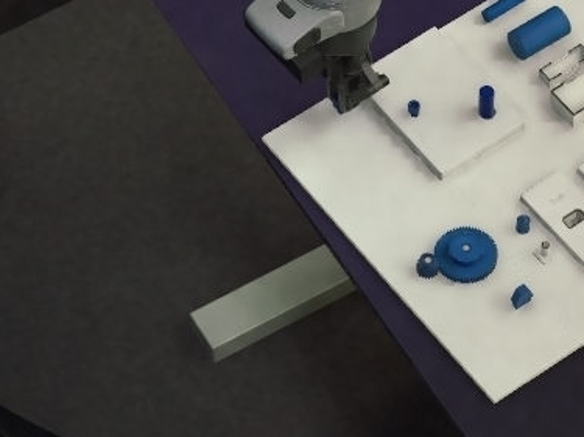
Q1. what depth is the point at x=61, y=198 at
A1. 3.57m

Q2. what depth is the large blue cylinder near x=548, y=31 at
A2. 2.58m

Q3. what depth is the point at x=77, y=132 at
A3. 3.63m

